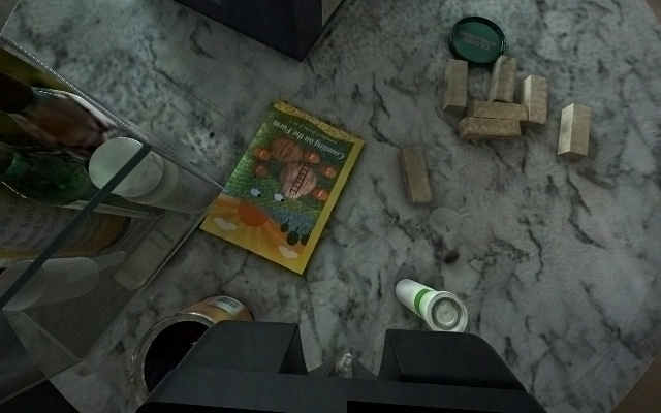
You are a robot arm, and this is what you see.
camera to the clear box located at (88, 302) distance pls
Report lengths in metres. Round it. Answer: ~0.18 m.
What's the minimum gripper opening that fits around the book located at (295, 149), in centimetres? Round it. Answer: ~13 cm.
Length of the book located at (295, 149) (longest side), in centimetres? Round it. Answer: ~19 cm.
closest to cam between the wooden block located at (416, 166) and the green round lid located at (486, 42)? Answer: The wooden block.
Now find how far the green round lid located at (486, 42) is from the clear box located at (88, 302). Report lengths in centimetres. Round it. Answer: ~58 cm.
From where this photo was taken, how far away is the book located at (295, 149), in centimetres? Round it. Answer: ~26 cm.
